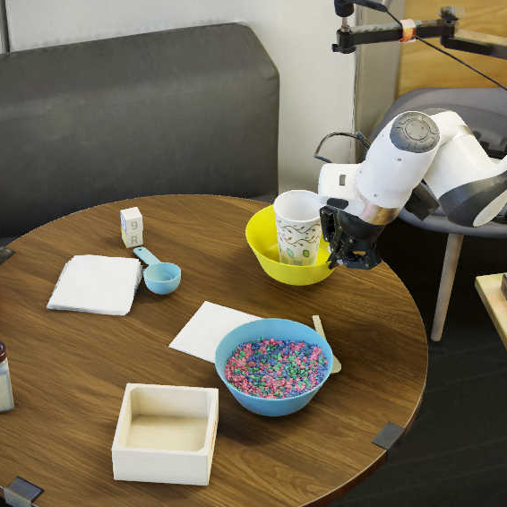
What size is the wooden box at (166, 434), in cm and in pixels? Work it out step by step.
True size ≈ 14.1 cm
Opposite edges: (115, 431), (215, 437)
Apparent size = √((215 - 115)² + (437 - 431)²) = 100 px
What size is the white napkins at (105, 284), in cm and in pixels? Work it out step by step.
True size ≈ 12.9 cm
Opposite edges: (58, 280), (137, 288)
Apparent size = √((137 - 58)² + (288 - 280)²) = 79 px
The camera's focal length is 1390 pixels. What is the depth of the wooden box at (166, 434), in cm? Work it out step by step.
Depth = focal length × true size / apparent size = 1390 × 14.1 / 100 = 196.0 cm
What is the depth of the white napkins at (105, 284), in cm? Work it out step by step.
Depth = focal length × true size / apparent size = 1390 × 12.9 / 79 = 227.0 cm
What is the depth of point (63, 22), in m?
3.488
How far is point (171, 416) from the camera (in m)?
2.034
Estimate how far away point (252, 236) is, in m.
2.271
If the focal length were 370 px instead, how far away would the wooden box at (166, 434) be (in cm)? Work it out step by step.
Depth = focal length × true size / apparent size = 370 × 14.1 / 100 = 52.2 cm
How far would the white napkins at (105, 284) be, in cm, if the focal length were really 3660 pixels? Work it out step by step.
Depth = focal length × true size / apparent size = 3660 × 12.9 / 79 = 597.6 cm
